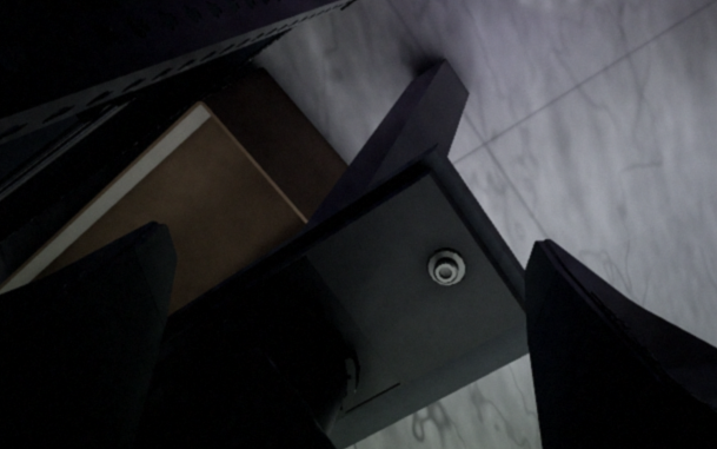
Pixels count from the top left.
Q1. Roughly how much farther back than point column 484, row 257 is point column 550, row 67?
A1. 67.4 centimeters

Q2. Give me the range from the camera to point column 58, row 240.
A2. 102.0 centimeters

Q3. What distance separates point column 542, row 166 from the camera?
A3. 105.8 centimeters

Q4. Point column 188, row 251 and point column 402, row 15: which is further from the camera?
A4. Point column 188, row 251

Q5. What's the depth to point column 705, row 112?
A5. 100.0 centimeters

